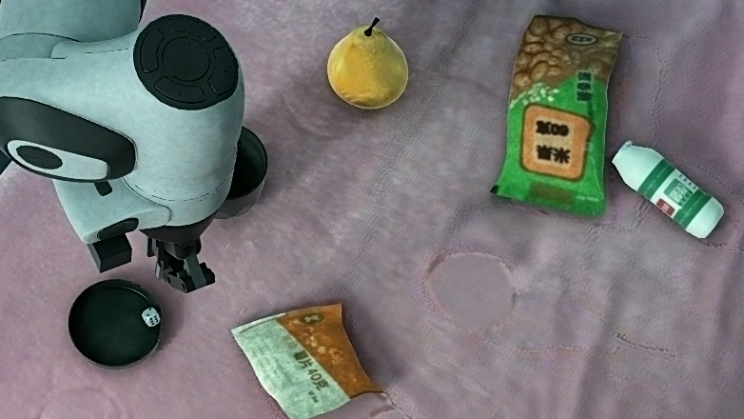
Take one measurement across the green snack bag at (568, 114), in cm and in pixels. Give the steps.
Physical span ≈ 9.3 cm
Edge pixels: (508, 103), (605, 121)
Span in the image = √((605 - 508)² + (121 - 103)²) = 99 px
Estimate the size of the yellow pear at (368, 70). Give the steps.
Physical span ≈ 7.3 cm
Edge pixels: (344, 37), (391, 102)
Span in the image = √((391 - 344)² + (102 - 37)²) = 80 px
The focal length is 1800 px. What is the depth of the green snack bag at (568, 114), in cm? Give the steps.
Depth = focal length × physical span / span in the image = 1800 × 9.3 / 99 = 169.1 cm
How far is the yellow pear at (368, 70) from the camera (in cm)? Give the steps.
Depth = focal length × physical span / span in the image = 1800 × 7.3 / 80 = 164.2 cm
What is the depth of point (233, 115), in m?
1.213
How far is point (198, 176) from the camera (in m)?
1.268
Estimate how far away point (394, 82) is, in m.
1.649
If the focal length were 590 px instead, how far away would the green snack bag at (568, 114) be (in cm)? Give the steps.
Depth = focal length × physical span / span in the image = 590 × 9.3 / 99 = 55.4 cm
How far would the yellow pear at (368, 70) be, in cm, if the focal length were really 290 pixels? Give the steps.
Depth = focal length × physical span / span in the image = 290 × 7.3 / 80 = 26.5 cm
